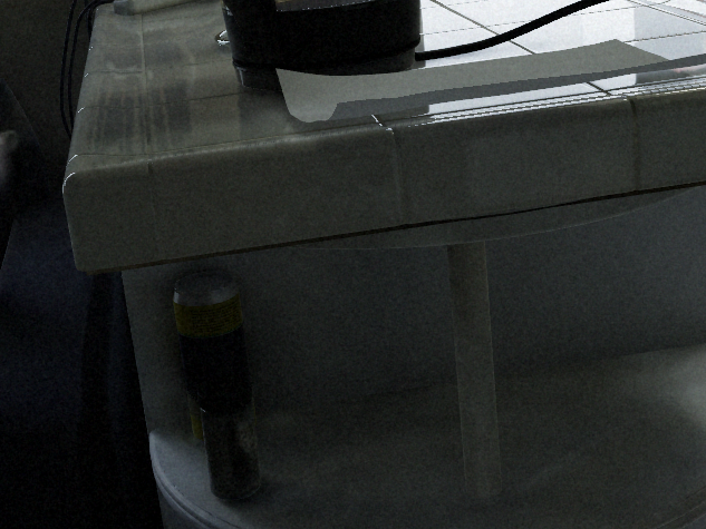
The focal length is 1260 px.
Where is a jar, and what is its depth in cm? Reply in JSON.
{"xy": [235, 461], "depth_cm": 100.1}
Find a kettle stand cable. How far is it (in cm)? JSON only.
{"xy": [481, 45], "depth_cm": 103.0}
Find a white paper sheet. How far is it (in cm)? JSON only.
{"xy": [553, 68], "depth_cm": 93.1}
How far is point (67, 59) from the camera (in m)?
2.106
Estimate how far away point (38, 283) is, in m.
1.610
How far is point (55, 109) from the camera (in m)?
2.127
